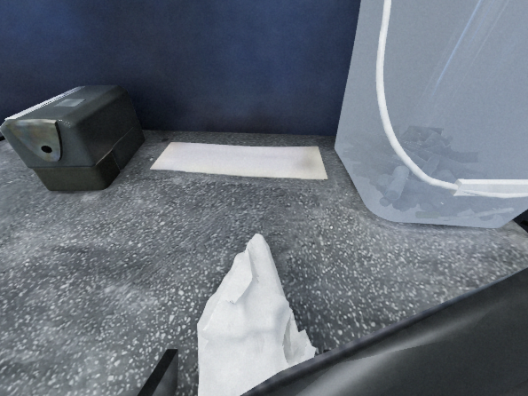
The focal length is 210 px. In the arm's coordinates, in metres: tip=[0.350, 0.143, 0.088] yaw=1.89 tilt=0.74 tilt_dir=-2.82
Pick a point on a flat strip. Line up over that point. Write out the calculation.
Flat strip: at (251, 165)
Going straight down, the gripper lands at: (251, 358)
Offset right in the picture: about 0.002 m
Offset up in the picture: about 0.237 m
Picture right, in the arm's axes = (cos(yaw), sin(yaw)) = (cos(1.89), sin(1.89)) = (-0.314, 0.949)
Picture up, in the arm's axes = (-sin(yaw), cos(yaw)) = (-0.949, -0.314)
Move = offset right * picture right + offset up * picture up = 0.002 * (-0.314, 0.949) + 0.237 * (-0.949, -0.314) = (-0.226, -0.073) m
Target = tip + move = (0.350, 0.143) + (-0.226, -0.073) = (0.124, 0.070) m
Length of the move = sqrt((-0.226)^2 + (-0.073)^2) = 0.237 m
Lined up before moving (within 0.02 m)? 0.237 >= 0.02, so no
